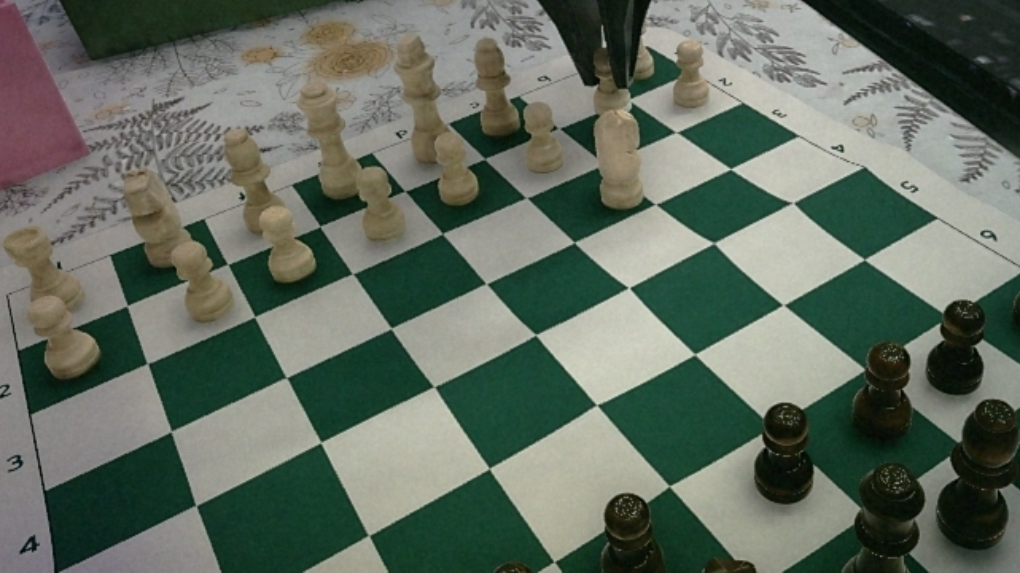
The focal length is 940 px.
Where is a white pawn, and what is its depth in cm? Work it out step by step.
Position in the image: (287, 271)
Opposite edges: (273, 206), (298, 281)
Apparent size = sqrt((298 - 273)^2 + (281 - 206)^2) = 79 px
Physical size: about 2.9 cm
Distance = focal length * physical size / apparent size = 940 * 2.9 / 79 = 34.5 cm
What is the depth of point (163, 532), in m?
0.26
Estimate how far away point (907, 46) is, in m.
0.47
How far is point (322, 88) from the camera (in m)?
0.36
